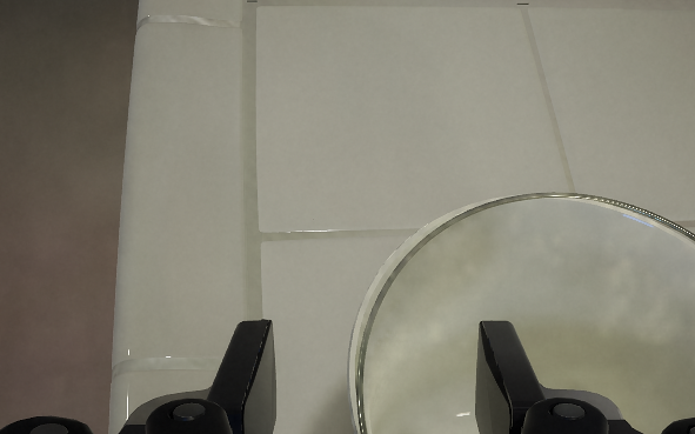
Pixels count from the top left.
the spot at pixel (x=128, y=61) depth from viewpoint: 153.4 cm.
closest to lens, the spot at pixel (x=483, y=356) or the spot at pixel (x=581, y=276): The spot at pixel (x=483, y=356).
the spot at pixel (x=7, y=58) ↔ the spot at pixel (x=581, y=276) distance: 148.4 cm.
